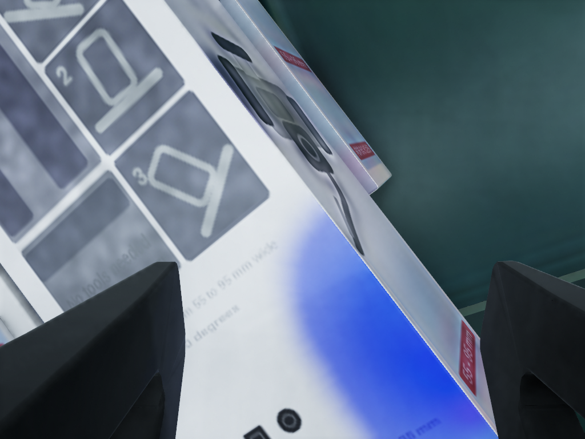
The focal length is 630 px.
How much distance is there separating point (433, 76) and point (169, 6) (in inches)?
3.63

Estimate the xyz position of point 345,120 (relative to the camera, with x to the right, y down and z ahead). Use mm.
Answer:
(15, -28, 181)

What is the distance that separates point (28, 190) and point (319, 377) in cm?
7.0

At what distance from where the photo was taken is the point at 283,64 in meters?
0.152

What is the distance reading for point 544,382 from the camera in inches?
2.57

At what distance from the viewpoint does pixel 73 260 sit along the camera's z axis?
130mm

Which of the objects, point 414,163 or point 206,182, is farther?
point 414,163

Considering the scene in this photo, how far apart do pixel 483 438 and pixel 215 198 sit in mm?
64

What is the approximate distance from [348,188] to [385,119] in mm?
58

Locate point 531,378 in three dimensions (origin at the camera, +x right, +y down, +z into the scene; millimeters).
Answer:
(27, 18, 71)

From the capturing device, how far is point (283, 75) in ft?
0.501

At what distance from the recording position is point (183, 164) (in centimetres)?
11.9

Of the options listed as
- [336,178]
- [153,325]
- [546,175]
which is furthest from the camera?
[546,175]

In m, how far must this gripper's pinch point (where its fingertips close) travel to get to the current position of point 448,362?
0.041

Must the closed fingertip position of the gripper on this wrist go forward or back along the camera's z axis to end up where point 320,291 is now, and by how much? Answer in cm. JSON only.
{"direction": "forward", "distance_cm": 3.1}

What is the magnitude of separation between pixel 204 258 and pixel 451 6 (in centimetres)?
10.7

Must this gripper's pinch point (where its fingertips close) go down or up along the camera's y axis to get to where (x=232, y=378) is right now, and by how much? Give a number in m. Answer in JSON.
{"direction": "down", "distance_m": 0.020}

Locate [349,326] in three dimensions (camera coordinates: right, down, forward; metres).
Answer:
(0.010, 0.019, 0.115)

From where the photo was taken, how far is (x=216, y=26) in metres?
0.135

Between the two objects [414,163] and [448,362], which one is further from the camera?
[414,163]

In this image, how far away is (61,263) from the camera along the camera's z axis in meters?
0.131

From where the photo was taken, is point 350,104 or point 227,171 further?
point 350,104

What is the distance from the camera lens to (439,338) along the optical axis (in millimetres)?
120

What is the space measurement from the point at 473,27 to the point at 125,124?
10.6 centimetres

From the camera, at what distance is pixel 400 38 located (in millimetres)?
183

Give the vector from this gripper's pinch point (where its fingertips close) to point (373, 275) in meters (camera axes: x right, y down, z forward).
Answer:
(0.009, -0.001, 0.028)

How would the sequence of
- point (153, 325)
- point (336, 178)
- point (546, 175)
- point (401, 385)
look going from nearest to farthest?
point (153, 325) < point (401, 385) < point (336, 178) < point (546, 175)
